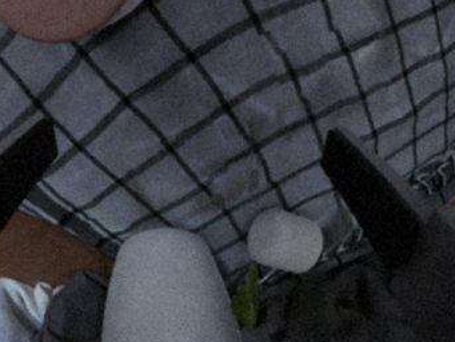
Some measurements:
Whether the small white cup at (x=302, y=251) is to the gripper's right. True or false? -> true
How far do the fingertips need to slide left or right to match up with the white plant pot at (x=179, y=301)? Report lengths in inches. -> Roughly 0.6 in left for the white plant pot at (x=179, y=301).
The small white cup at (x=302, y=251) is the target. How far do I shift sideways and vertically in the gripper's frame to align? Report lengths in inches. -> To center the small white cup at (x=302, y=251) on the tool axis, the gripper moves 4.4 in right and 7.4 in down.
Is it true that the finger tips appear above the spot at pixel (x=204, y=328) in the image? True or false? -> True.
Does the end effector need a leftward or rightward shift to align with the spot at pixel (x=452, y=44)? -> The spot at pixel (x=452, y=44)? right.
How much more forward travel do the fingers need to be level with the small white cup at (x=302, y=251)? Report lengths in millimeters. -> Something like 131 mm.
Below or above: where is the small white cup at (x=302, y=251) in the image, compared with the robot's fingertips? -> The small white cup at (x=302, y=251) appears below the robot's fingertips in the image.
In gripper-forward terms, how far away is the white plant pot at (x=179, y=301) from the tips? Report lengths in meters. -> It's 0.072 m.
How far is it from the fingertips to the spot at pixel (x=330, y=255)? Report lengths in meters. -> Roughly 0.365 m.
